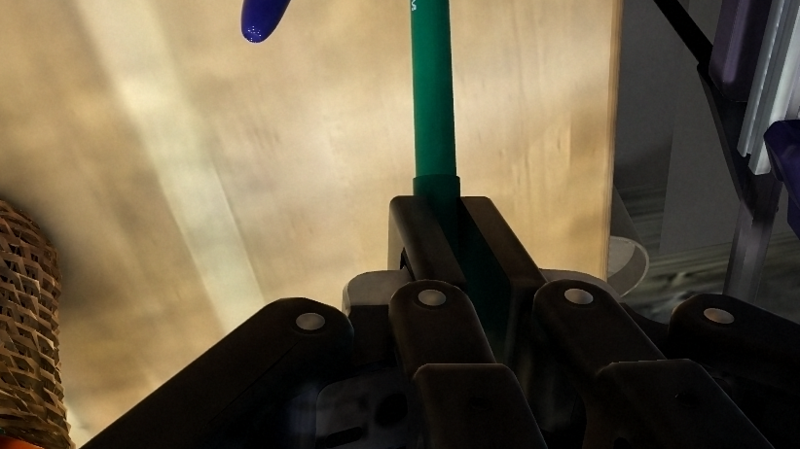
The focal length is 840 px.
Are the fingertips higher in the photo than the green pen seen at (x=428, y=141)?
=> no
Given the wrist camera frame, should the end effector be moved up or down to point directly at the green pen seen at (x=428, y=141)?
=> up
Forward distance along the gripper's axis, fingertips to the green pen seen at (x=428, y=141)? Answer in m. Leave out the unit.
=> 0.006
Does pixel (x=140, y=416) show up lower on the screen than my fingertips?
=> yes
